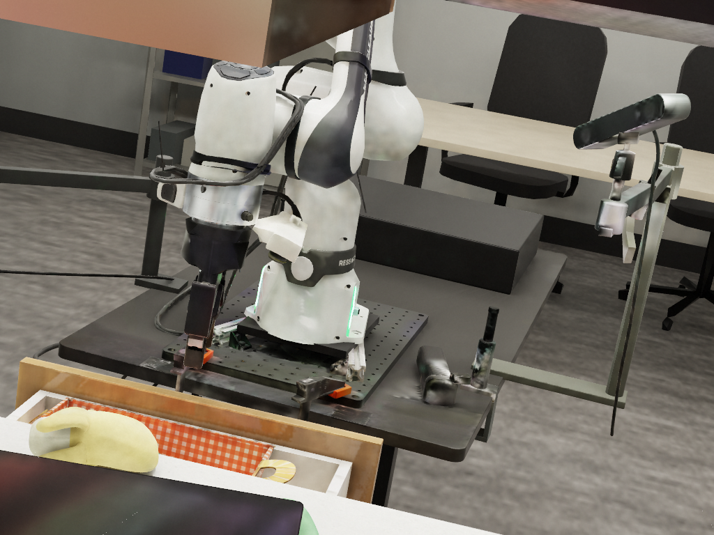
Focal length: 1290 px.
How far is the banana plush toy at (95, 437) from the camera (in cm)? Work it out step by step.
Real size ≈ 12.3 cm
Endpoints: (30, 427), (158, 448)
Size in the image = sqrt((158 - 30)^2 + (448 - 427)^2) = 130 px
Depth = focal length * real size / size in the image = 1290 * 12.3 / 130 = 122.1 cm
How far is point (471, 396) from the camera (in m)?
1.912
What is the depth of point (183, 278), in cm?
223.3
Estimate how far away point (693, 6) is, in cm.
50.6
